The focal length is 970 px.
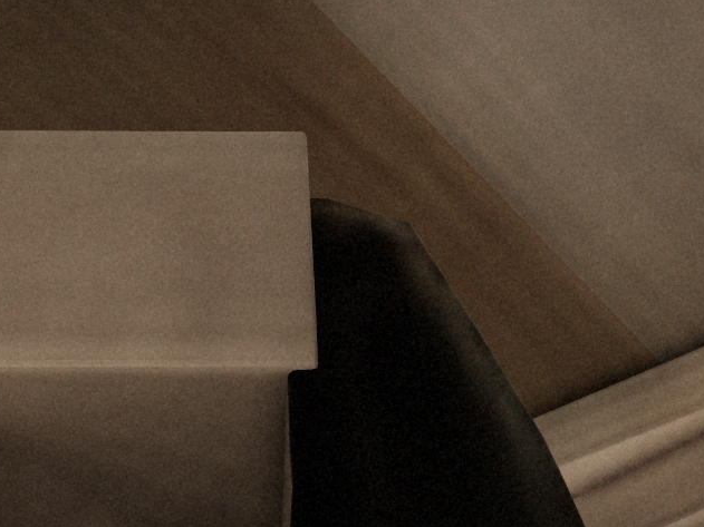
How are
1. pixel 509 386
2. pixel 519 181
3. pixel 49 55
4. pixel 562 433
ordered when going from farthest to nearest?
pixel 562 433 → pixel 519 181 → pixel 49 55 → pixel 509 386

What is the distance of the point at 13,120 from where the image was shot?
0.488 ft

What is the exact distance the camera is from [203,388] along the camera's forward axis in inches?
2.29

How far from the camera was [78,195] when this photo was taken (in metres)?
0.071

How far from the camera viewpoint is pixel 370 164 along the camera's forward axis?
0.159 meters

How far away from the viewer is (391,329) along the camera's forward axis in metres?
0.061

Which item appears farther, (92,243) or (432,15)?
(432,15)

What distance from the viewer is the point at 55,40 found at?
0.141 m

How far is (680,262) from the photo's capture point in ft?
0.580

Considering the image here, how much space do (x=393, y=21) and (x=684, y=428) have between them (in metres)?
0.094

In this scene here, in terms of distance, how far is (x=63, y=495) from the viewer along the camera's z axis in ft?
0.208

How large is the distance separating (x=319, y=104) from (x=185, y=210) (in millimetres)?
84

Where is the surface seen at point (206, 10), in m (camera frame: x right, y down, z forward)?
(-0.021, -0.037, 0.140)

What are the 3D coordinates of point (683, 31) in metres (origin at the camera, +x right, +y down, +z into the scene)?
(0.049, -0.035, 0.149)

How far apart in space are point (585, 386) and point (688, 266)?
0.032m

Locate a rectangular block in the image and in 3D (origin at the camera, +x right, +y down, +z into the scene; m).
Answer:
(653, 495), at (0.055, 0.042, 0.182)

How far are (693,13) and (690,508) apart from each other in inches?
3.37
